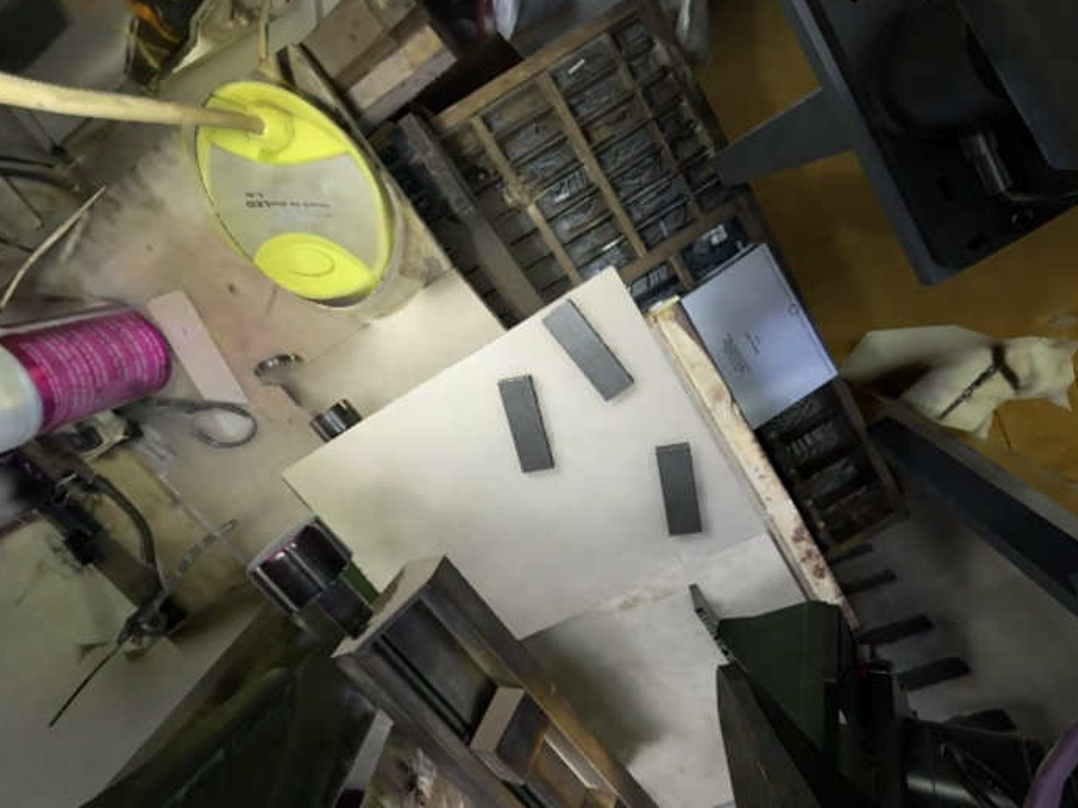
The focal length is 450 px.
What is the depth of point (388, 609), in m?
0.193
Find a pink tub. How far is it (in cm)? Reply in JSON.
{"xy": [35, 375], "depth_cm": 34.2}
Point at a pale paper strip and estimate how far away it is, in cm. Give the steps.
Location: (179, 306)
Edges: (163, 295), (227, 401)
Apparent span = √((227 - 163)² + (401 - 295)²) = 124 px
True span ≈ 11.6 cm
Depth = focal length × true span / apparent span = 450 × 11.6 / 124 = 42.1 cm
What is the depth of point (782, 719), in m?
0.076
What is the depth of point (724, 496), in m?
0.319
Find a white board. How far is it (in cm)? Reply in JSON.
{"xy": [394, 468], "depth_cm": 33.1}
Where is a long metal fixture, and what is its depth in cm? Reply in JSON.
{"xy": [510, 753], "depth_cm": 19.7}
